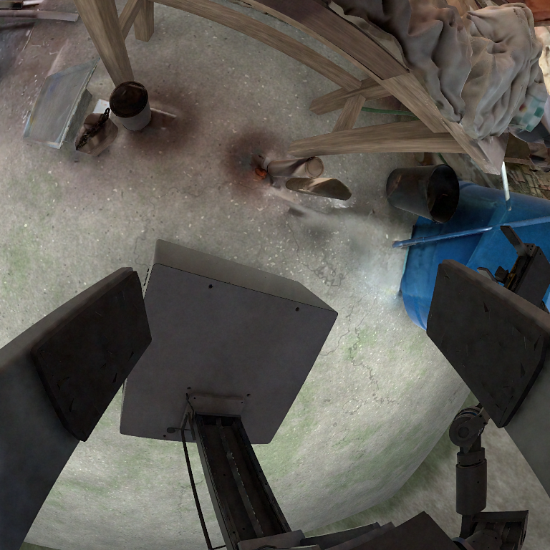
In the plane normal to the approach direction, the tool must move to align with the crumpled cloth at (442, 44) by 170 mm to the right and 200 mm up.
Compared with the jaws, the point at (390, 538) is off to the right.
Reaching the point at (468, 49) means the fingers travel 216 mm to the right, 214 mm up and 207 mm forward.
